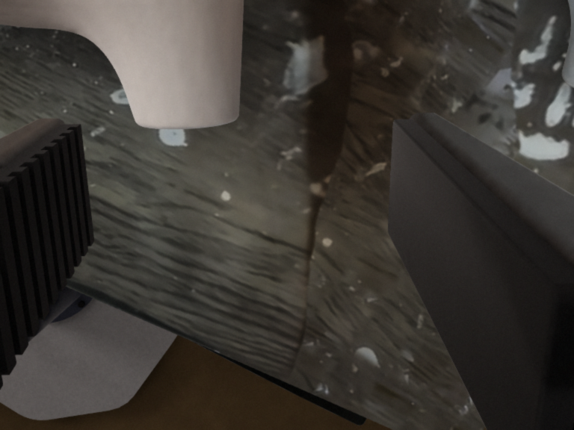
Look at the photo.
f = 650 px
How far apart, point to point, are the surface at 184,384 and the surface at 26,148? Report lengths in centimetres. 103.7 cm
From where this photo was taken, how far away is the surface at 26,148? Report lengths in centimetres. 8.9 cm
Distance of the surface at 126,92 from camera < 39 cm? Yes
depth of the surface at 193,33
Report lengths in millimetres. 187 mm
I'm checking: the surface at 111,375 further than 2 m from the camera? No
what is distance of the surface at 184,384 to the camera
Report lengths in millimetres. 1076 mm
